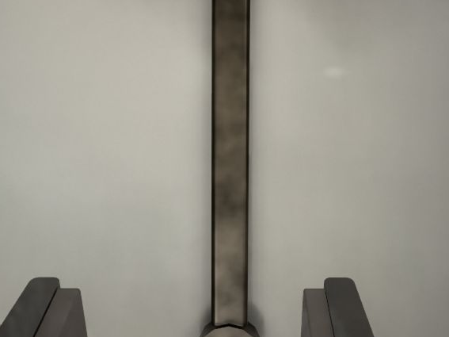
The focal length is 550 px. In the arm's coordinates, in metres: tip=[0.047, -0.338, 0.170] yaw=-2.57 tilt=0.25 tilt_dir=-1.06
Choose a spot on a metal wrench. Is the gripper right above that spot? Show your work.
Metal wrench: pixel (229, 286)
Where the gripper would land: (215, 193)
Error right in the picture ≈ 0.005 m
Error up in the picture ≈ -0.028 m
Picture right, in the arm's axes = (cos(yaw), sin(yaw)) = (cos(-2.57), sin(-2.57)) = (-0.841, -0.541)
Picture up, in the arm's axes = (-sin(yaw), cos(yaw)) = (0.541, -0.841)
Move = error right × picture right + error up × picture up = 0.005 × (-0.841, -0.541) + (-0.028) × (0.541, -0.841) = (-0.019, 0.021) m
New position = tip + move = (0.047, -0.338) + (-0.019, 0.021) = (0.028, -0.317) m
Distance to move = √((-0.019)² + 0.021²) = 0.028 m
Lined up (within 0.02 m)? 0.028 ≥ 0.02, so no
